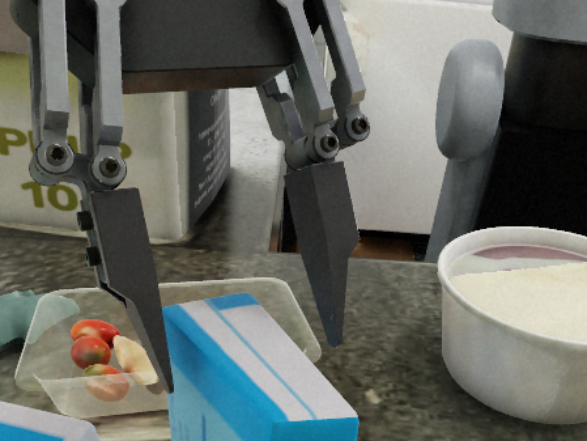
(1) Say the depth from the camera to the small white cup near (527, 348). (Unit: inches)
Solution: About 12.9 in.
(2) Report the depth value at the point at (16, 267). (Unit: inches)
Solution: Estimated at 18.9 in.
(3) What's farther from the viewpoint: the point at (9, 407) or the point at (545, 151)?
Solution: The point at (545, 151), by depth.
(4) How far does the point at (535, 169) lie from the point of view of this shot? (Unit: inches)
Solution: Around 31.5 in.
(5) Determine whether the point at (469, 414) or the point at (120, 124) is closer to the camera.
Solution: The point at (120, 124) is closest.
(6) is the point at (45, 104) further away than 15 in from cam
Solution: No
